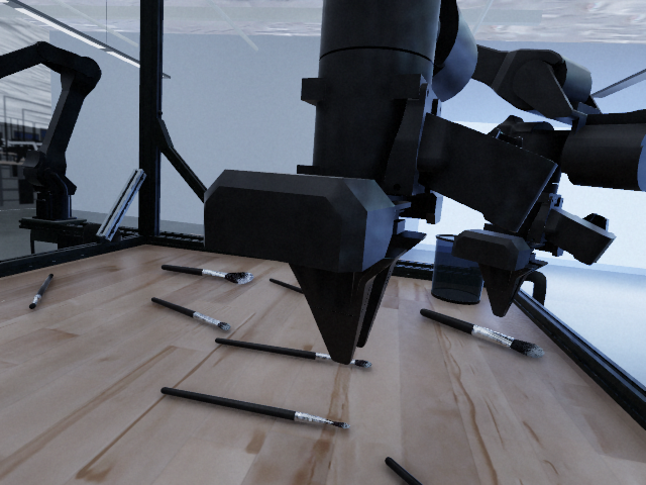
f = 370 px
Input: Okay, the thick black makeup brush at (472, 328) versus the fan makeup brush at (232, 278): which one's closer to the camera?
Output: The thick black makeup brush.
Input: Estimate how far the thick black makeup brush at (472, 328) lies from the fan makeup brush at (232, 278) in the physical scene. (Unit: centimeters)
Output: 35.2cm.
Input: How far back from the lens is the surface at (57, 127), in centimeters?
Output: 85.2cm.
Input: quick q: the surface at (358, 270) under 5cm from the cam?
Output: No.
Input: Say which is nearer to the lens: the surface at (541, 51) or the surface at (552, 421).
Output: The surface at (552, 421).
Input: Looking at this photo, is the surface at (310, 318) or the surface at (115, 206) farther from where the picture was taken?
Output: The surface at (115, 206).
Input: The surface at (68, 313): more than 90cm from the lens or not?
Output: No.
